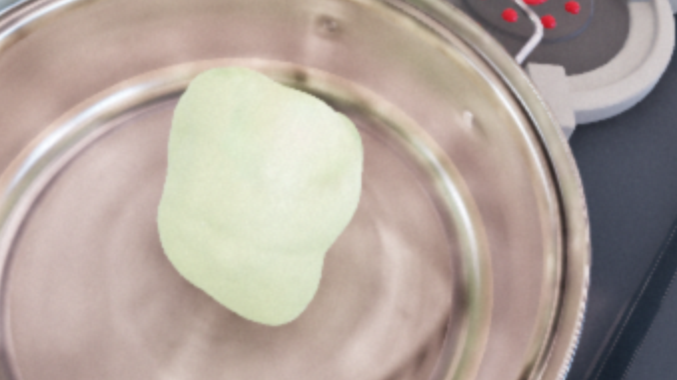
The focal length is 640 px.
> How much depth separates the green toy broccoli at (280, 183) from point (406, 63)?
1. 13.0 centimetres 2. 1.7 centimetres 3. 6.6 centimetres 4. 3.3 centimetres
4
> Please compute the straight-line distance between point (406, 63) and the green toy broccoli at (280, 183).
1. 4.5 centimetres 2. 2.3 centimetres 3. 9.1 centimetres 4. 18.2 centimetres
1
> Between point (542, 347) and point (508, 147), how far is it?
1. 3.6 centimetres 2. 0.8 centimetres 3. 1.7 centimetres
1
> What distance separates point (508, 147) from the camera?
1. 10.5 centimetres 2. 2.4 centimetres 3. 1.2 centimetres 4. 5.0 centimetres
1
> Estimate the distance from the camera to point (542, 347).
1. 5.1 centimetres 2. 8.2 centimetres
2
> Is it the case that point (552, 39) is closer to the camera than point (12, 305)?
1. No 2. Yes
1
